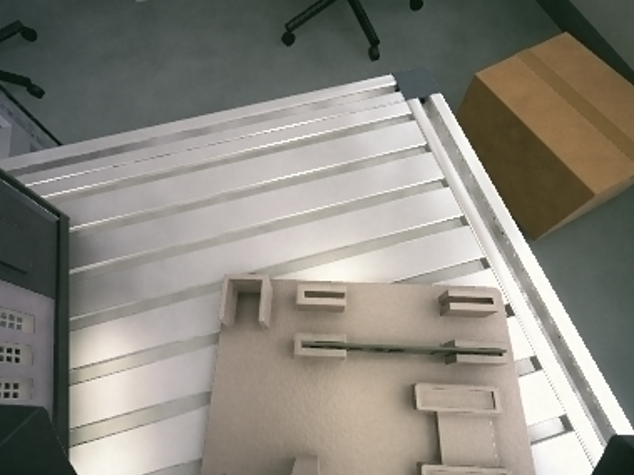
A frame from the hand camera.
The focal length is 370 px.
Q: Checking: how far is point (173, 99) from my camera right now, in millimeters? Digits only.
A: 1428
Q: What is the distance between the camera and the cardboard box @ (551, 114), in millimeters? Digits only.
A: 996
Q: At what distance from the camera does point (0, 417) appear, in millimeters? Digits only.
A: 45
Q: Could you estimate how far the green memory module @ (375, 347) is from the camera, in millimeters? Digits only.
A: 250
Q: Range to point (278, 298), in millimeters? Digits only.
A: 293
